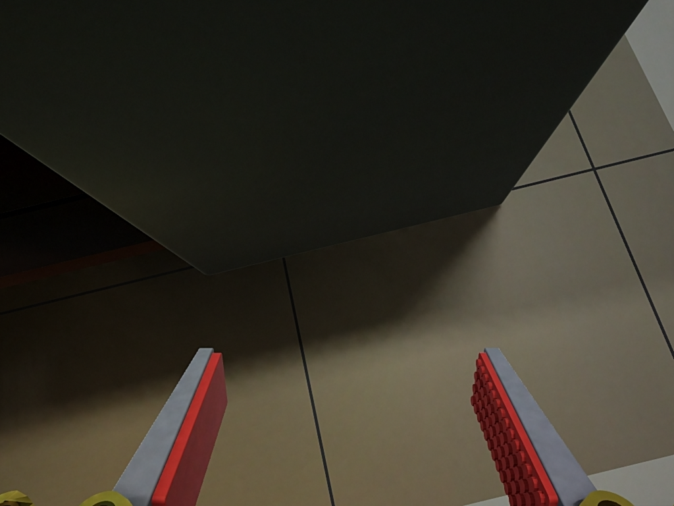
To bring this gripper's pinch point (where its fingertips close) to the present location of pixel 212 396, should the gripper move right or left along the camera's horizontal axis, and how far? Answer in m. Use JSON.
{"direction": "left", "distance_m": 0.042}

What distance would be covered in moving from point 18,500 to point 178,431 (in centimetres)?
3.5

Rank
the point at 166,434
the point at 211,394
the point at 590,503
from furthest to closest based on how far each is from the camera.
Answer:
1. the point at 211,394
2. the point at 166,434
3. the point at 590,503

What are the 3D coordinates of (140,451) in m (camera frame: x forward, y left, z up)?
(0.114, 0.048, -0.049)

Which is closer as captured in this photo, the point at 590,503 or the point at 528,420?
the point at 590,503

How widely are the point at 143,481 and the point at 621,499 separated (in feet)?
0.34

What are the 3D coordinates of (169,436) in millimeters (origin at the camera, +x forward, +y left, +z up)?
(119, 43, -47)

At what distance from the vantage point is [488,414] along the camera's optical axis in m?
0.14

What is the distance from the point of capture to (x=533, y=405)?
129mm

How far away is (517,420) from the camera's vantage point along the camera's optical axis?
0.411 ft

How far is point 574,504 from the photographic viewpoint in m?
0.10

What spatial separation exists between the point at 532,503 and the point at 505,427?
21 millimetres

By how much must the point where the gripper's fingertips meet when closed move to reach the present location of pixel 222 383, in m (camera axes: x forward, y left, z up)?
(-0.016, 0.042, -0.006)

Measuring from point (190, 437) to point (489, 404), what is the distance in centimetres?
8.7

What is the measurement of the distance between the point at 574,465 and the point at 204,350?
0.11m

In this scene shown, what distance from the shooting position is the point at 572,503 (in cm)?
10.1

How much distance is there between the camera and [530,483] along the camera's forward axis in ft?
0.36

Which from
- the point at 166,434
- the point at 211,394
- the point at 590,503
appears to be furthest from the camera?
the point at 211,394

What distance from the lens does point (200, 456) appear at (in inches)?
5.12

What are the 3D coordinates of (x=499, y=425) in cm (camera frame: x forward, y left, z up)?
(13.3, -4.6, -4.9)

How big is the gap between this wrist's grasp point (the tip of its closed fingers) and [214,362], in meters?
0.05

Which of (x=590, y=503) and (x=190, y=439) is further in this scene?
(x=190, y=439)

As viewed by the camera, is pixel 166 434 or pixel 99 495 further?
pixel 166 434

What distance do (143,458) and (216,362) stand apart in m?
0.04

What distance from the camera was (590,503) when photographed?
0.10m

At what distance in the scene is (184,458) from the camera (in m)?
0.12
